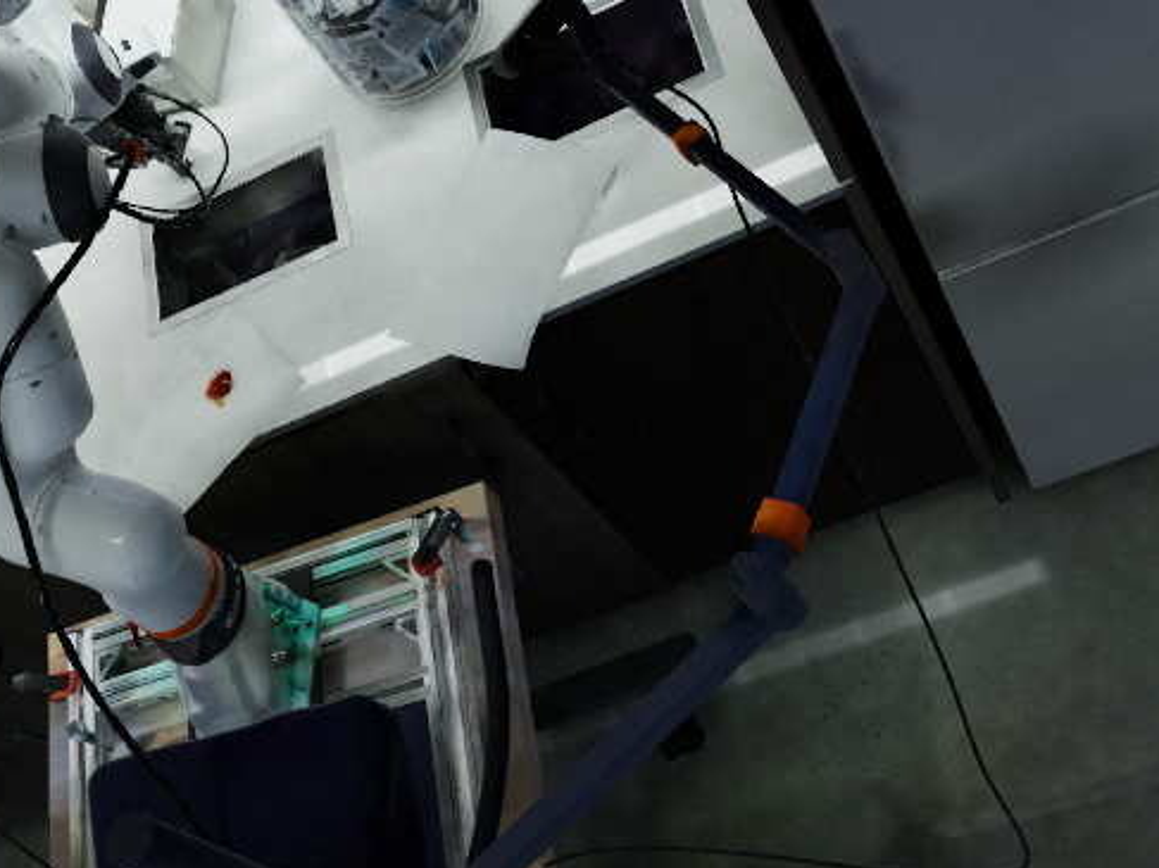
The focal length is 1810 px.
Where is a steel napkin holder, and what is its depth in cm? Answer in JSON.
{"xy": [212, 17], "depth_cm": 236.3}
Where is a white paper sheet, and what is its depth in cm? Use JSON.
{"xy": [467, 300], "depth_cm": 203.4}
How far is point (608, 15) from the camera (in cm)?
212.9
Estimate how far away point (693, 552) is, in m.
2.55
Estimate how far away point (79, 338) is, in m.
2.30
